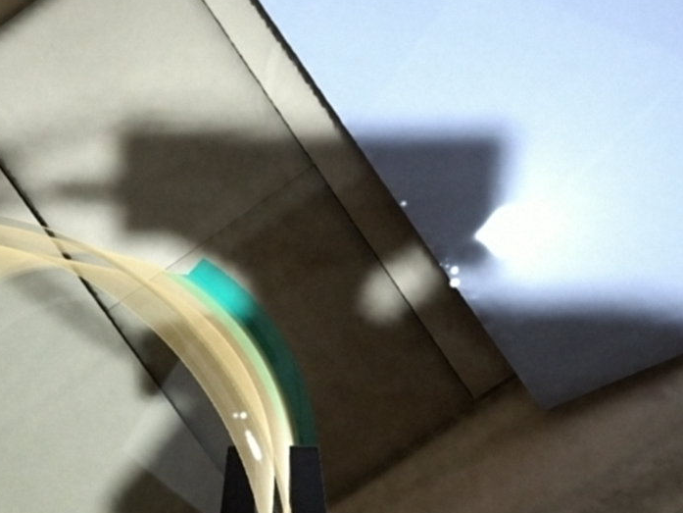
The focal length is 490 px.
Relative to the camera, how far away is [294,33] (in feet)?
0.60

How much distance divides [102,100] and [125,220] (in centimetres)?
5.6

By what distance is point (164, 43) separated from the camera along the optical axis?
0.22 metres

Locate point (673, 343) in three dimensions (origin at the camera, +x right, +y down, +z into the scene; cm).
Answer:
(11.0, 3.1, 18.4)

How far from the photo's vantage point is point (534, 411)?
20.7 cm

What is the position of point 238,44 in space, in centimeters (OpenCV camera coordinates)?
(-4.9, -9.4, 22.4)

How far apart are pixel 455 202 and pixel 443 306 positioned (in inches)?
2.48

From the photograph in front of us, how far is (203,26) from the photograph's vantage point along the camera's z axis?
8.92 inches

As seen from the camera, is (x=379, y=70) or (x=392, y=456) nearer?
(x=379, y=70)

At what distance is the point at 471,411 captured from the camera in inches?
9.27

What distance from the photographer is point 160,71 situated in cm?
22.3

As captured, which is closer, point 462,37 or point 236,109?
point 462,37

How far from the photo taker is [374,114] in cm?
18.5

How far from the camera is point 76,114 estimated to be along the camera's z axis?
217 millimetres

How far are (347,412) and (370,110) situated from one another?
133 mm

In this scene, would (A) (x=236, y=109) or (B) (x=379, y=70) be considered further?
(A) (x=236, y=109)

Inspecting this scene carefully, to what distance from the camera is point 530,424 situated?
0.20 metres

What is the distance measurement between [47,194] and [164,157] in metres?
0.06

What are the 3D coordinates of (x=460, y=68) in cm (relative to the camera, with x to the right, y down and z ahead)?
(3.7, -6.2, 18.0)

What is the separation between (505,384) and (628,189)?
0.340ft
